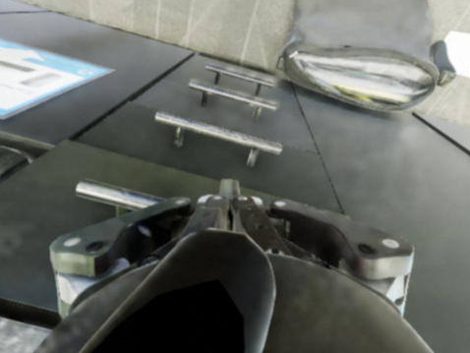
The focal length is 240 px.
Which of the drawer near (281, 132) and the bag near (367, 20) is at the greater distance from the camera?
bag

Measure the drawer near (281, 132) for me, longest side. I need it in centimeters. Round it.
30

